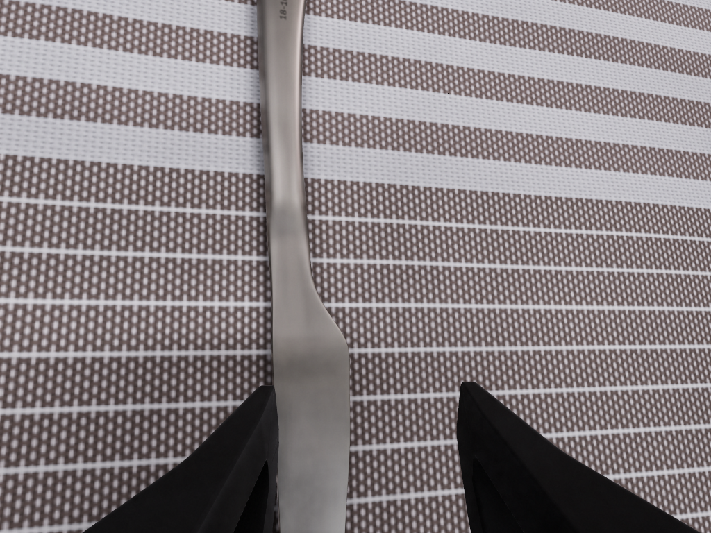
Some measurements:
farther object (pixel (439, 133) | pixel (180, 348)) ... pixel (439, 133)
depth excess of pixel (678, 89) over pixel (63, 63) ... 6.7cm
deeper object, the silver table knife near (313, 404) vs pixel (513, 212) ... pixel (513, 212)
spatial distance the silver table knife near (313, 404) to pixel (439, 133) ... 9.5cm
